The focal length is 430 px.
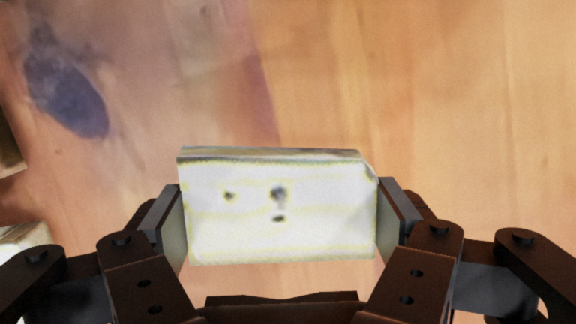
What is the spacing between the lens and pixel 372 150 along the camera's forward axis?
21.7 cm

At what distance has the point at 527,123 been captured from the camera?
0.214 meters

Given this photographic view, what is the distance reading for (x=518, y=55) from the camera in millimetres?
204

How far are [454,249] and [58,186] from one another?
198 mm

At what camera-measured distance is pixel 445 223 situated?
108 millimetres

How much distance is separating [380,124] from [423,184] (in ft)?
0.131

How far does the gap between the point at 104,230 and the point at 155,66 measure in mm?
92

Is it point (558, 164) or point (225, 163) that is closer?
point (225, 163)

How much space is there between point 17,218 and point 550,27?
28.1 cm

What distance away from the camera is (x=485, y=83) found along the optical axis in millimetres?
208

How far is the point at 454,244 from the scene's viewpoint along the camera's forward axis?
102mm

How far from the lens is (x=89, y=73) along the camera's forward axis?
0.668ft

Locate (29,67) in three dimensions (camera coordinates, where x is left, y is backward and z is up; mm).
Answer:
(122, -202, 44)

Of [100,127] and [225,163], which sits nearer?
[225,163]

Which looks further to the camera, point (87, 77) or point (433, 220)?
point (87, 77)

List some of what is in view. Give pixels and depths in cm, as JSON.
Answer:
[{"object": "small pale wooden block", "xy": [328, 217], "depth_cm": 14.5}]

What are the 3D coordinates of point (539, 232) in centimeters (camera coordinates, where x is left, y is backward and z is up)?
(-13.6, -23.2, -3.8)

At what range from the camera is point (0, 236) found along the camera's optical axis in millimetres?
210
